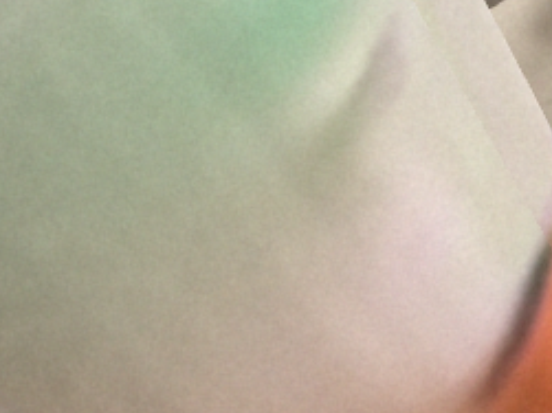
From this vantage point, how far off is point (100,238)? 0.108 meters, roughly.
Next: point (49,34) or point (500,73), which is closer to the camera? Point (49,34), I think.
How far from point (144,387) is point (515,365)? Best guess: 0.041 meters.
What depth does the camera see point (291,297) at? Roughly 0.114 meters from the viewpoint.
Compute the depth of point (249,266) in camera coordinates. 0.111 meters, roughly.
